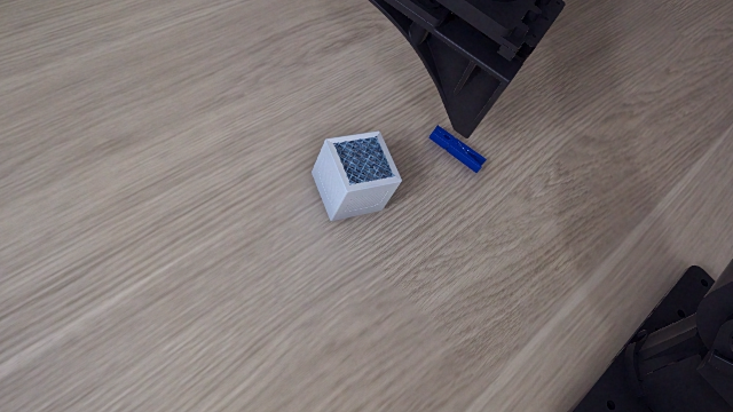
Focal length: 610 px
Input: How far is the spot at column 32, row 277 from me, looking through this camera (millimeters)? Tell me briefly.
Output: 320mm, roughly.
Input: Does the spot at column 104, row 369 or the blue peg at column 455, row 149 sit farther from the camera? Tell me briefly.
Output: The farther one is the blue peg at column 455, row 149.
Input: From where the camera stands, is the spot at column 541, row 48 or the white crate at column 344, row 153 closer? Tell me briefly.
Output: The white crate at column 344, row 153, I think.
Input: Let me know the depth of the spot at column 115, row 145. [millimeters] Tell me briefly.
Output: Depth: 372mm.
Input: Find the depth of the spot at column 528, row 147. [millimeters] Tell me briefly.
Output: I'd say 481mm.
